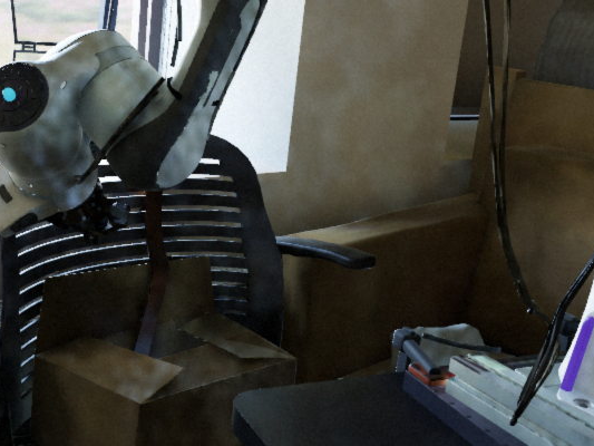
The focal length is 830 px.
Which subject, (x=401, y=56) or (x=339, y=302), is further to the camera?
(x=401, y=56)

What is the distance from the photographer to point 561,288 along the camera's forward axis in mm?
1717

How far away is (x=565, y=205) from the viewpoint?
176.1cm

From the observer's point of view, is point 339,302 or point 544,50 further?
point 544,50

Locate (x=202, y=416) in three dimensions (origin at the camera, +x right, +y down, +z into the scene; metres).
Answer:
(-0.128, 0.261, 1.122)

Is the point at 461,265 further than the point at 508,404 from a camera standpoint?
Yes

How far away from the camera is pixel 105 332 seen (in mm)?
1225

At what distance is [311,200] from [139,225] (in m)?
0.419

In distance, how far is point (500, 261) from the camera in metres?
1.823

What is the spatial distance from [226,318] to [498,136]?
0.994 metres

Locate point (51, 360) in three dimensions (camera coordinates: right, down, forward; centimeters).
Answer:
(-33.2, 18.6, 112.2)

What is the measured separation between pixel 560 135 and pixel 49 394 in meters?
1.322

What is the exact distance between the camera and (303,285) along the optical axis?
1.492 metres

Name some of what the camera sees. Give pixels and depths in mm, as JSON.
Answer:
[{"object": "dark brown belt", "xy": [154, 245], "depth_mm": 1297}]

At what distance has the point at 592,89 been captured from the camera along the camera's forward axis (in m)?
1.913

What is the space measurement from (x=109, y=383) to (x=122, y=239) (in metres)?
0.298

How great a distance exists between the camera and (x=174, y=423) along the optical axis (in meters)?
1.083

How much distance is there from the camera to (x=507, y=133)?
2042 mm
